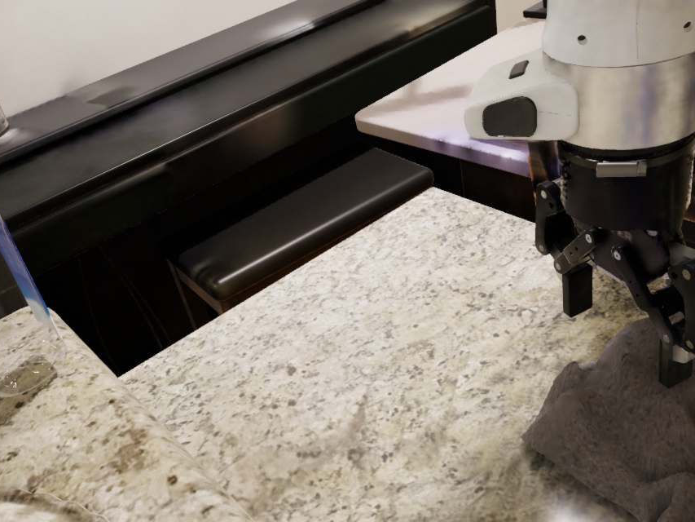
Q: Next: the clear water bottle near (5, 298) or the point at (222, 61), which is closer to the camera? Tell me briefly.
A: the clear water bottle near (5, 298)
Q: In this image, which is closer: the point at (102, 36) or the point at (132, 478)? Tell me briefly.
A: The point at (132, 478), it seems.
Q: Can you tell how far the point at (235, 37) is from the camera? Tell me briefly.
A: Approximately 1.86 meters.
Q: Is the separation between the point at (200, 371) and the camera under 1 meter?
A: Yes.
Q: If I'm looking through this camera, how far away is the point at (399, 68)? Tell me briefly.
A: 1.80 meters, roughly.
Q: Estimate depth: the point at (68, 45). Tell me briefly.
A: Maybe 1.73 meters.
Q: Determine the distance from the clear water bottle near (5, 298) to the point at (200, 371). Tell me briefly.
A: Somewhere around 0.24 meters.
